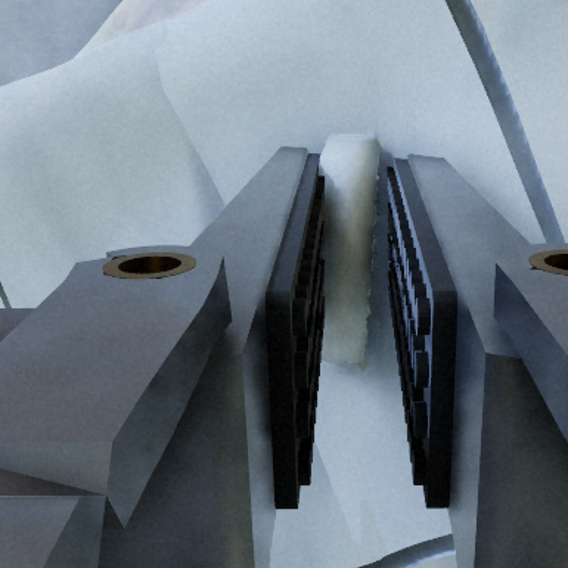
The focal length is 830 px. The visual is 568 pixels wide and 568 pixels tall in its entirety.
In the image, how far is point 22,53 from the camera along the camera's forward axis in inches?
11.95

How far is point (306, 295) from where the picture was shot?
71 mm

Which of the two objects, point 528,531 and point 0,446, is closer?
point 0,446

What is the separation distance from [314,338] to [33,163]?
79 millimetres

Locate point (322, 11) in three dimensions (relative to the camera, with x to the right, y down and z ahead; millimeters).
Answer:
(6, -41, 127)

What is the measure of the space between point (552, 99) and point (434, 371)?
6.7 centimetres

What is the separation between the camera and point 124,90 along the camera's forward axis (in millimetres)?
141

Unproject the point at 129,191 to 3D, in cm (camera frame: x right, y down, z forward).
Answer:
(-2.6, -1.6, 14.4)

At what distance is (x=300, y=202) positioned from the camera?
9.7 cm

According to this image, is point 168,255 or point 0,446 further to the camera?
point 168,255

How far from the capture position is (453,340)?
6.5cm

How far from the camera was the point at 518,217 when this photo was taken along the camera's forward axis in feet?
0.391

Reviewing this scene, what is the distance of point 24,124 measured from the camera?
5.68 inches

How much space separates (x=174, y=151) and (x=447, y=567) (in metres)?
0.081

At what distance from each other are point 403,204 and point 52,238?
0.071 metres

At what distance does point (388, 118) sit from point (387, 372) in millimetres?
39

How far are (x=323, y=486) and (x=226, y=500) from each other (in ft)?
0.273

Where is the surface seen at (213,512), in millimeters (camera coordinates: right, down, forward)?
(-5, 15, 54)

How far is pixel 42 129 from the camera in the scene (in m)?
0.144

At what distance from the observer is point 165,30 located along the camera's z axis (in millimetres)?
141
